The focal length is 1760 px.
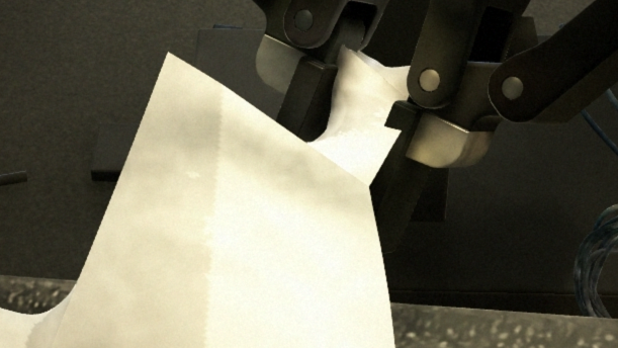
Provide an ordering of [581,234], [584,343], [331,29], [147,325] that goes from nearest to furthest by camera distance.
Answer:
[147,325] < [331,29] < [584,343] < [581,234]

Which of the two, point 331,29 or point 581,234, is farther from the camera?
point 581,234

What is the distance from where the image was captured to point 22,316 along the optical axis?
14.77 inches

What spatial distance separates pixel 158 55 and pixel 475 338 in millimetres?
1412

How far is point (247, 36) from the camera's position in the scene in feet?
5.660

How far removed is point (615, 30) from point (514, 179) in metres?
1.219

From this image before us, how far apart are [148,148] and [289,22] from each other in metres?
0.050

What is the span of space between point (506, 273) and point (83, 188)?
0.454 meters

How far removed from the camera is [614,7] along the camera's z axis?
370 millimetres

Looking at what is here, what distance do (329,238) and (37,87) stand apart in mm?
1487

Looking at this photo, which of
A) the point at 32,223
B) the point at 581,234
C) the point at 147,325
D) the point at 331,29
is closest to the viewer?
the point at 147,325

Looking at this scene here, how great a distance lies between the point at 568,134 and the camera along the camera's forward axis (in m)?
1.625

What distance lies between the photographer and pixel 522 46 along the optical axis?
1.355 feet

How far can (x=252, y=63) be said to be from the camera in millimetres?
1697

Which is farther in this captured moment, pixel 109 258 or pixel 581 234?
pixel 581 234

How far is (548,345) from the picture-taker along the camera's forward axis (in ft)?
1.570

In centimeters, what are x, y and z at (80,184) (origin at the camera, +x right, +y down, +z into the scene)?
(-22.4, 1.0, 172.9)

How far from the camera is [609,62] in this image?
1.236ft

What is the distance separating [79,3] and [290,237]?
1.590 m

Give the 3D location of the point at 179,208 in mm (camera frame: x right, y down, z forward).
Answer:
(-27, 7, 368)

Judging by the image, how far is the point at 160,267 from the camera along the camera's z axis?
362mm

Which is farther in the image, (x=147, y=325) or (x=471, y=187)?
(x=471, y=187)

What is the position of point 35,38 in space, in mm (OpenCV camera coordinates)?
(-292, -144, 1883)
